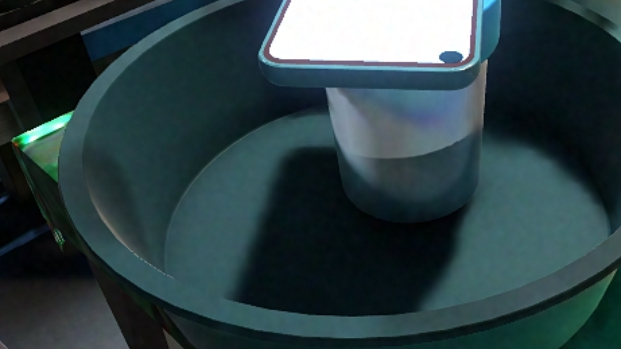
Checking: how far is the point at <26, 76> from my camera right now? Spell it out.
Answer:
Five hundred ninety-eight millimetres.
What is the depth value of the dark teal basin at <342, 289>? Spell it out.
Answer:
Three hundred thirty-nine millimetres.
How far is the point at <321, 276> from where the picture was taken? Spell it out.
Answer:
Three hundred forty-seven millimetres.
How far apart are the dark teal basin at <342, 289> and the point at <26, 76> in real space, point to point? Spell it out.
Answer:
Three hundred fifty-eight millimetres.
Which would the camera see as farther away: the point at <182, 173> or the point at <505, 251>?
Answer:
The point at <182, 173>.
